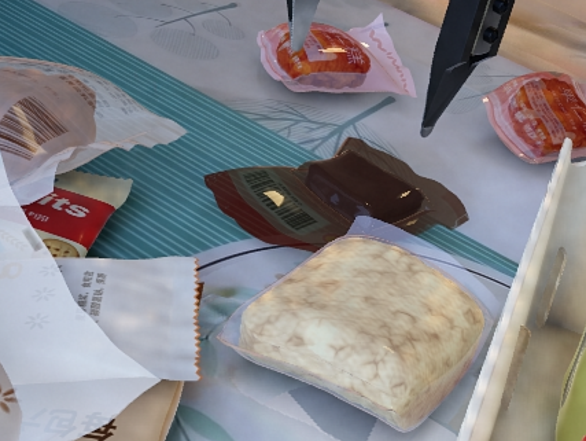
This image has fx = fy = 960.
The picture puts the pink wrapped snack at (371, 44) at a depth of 20.6 inches.
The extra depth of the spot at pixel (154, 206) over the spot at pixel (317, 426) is 3.2 inches.
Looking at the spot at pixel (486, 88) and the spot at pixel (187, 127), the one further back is the spot at pixel (486, 88).
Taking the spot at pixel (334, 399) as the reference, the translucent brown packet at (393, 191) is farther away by 3.4 inches.
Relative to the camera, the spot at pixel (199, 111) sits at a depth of 17.4 inches.
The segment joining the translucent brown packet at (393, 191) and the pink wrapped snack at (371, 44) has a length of 6.3 inches.
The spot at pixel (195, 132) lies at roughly 16.7 inches from the camera.
